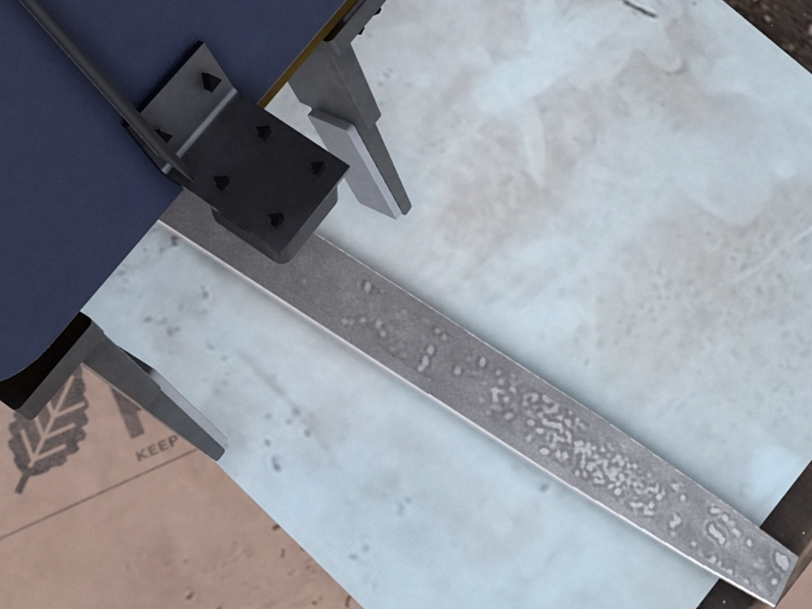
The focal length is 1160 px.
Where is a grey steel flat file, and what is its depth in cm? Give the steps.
Pixel: (316, 282)
Edges: (461, 420), (503, 354)
Size in pixels = sqrt((503 - 461)^2 + (420 - 354)^2) = 78 px
True size ≈ 2.8 cm
Distance = focal length * true size / size in pixels = 1160 * 2.8 / 78 = 41.6 cm
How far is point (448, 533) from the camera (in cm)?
39.2
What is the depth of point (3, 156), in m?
0.24
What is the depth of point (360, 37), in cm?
44.9
